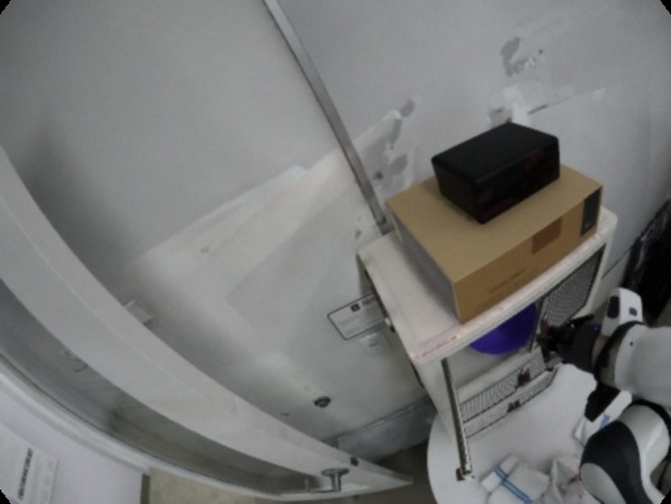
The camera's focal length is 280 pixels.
depth at the spot at (549, 192) - 33.6 cm
the white stacked cabinet at (493, 416) z distance from camera - 73.4 cm
the room door at (53, 313) depth - 24.9 cm
the cardboard box at (458, 250) distance from viewpoint - 34.8 cm
the white towel at (531, 486) distance to camera - 54.2 cm
range the white stacked cabinet at (493, 416) to the room door at (53, 313) - 114.4 cm
the spot at (344, 242) depth value - 62.3 cm
greater camera distance (the cabinet tier at (561, 294), the spot at (338, 402)) - the spot at (338, 402)
